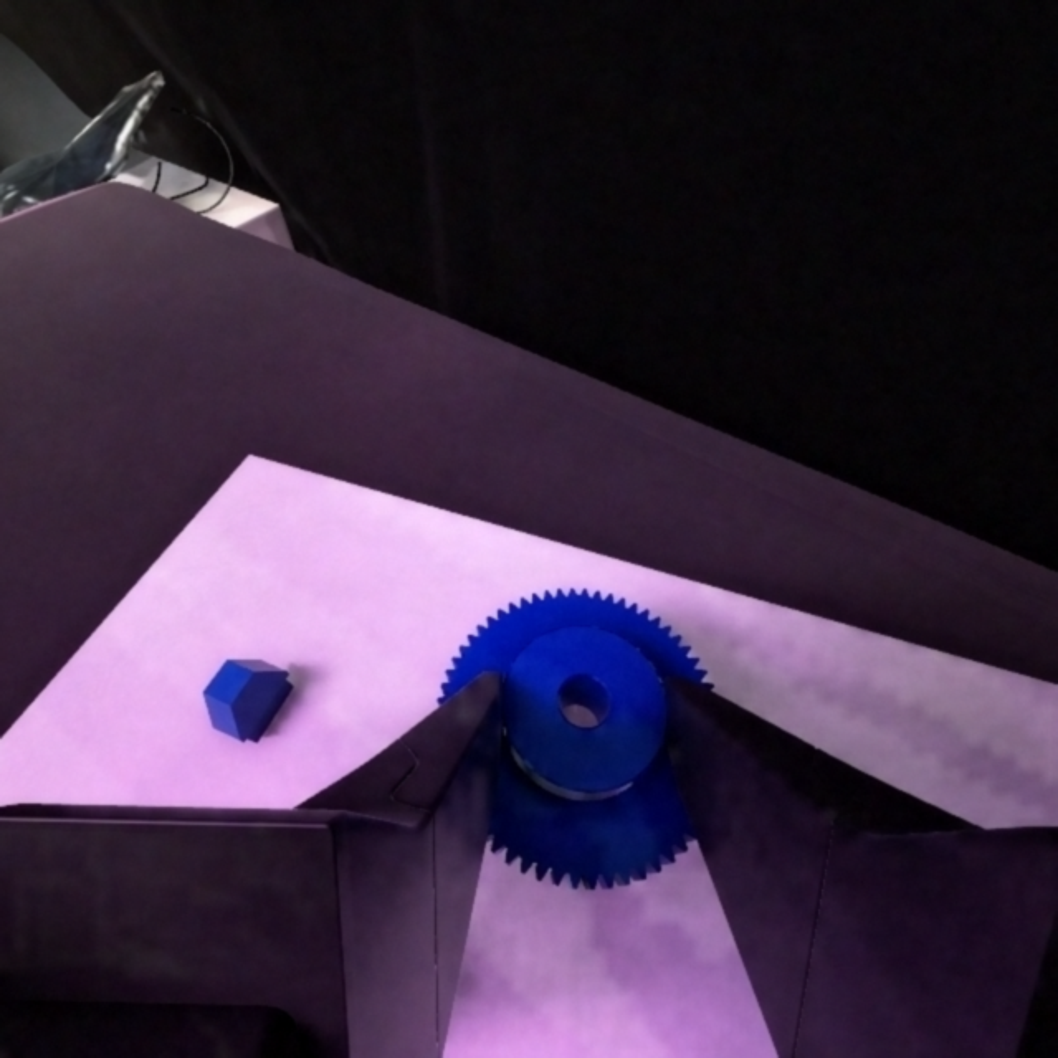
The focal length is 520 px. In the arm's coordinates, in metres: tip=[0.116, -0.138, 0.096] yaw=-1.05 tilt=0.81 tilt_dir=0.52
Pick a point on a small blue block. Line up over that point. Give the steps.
Small blue block: at (253, 700)
Where the gripper would land: (560, 754)
Offset right in the image: about -0.086 m
Offset up in the image: about 0.009 m
Image right, in the arm's axes = (cos(yaw), sin(yaw)) = (cos(-1.05), sin(-1.05)) = (0.498, -0.867)
Image up, in the arm's axes = (-sin(yaw), cos(yaw)) = (0.867, 0.498)
Move = offset right * image right + offset up * image up = -0.086 * (0.498, -0.867) + 0.009 * (0.867, 0.498) = (-0.035, 0.079) m
Goal = tip + move = (0.116, -0.138) + (-0.035, 0.079) = (0.081, -0.059) m
Length of the move = sqrt((-0.035)^2 + 0.079^2) = 0.086 m
Lined up before the move (within 0.02 m)? 0.086 >= 0.02, so no
